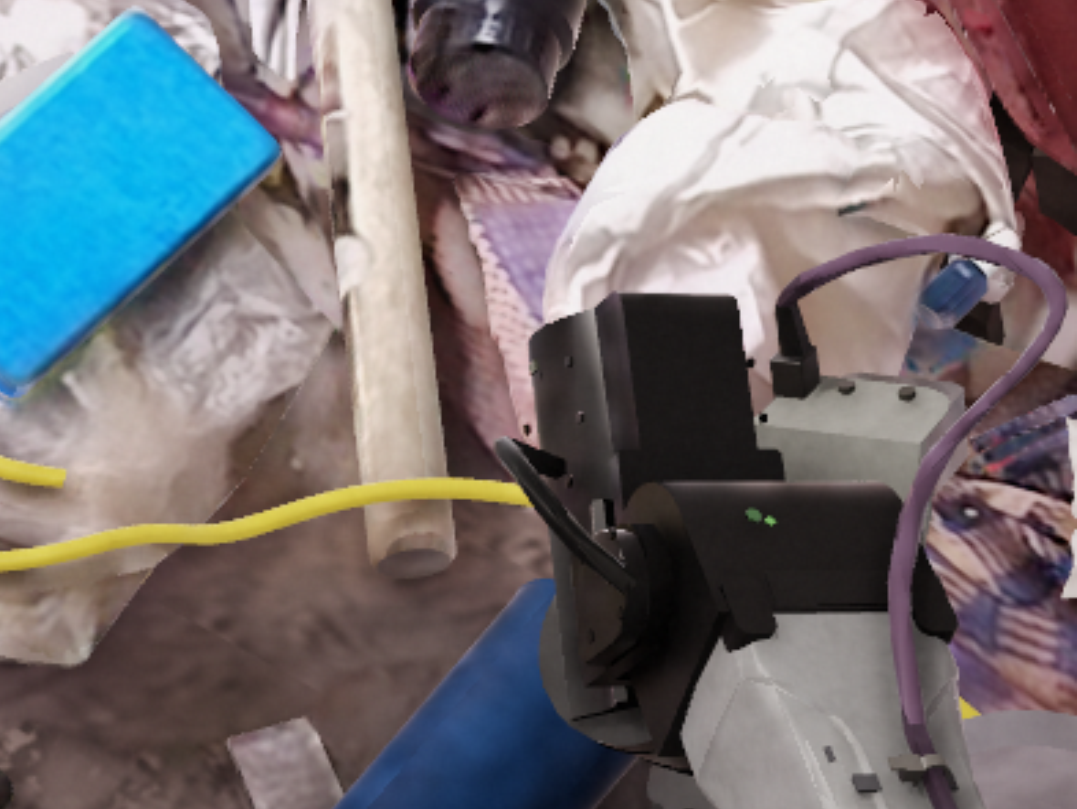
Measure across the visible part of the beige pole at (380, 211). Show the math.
Physical size ≈ 3.0 cm
Edges: (331, 217), (416, 208)
Apparent size = √((416 - 331)² + (217 - 208)²) = 85 px
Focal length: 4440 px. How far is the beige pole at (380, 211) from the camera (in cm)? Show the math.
Distance from the camera = focal length · physical size / apparent size = 4440 · 3.0 / 85 = 156.7 cm
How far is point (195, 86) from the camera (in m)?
1.557
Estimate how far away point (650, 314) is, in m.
1.250
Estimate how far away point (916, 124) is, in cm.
156.2
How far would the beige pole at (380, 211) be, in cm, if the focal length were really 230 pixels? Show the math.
Distance from the camera = focal length · physical size / apparent size = 230 · 3.0 / 85 = 8.1 cm
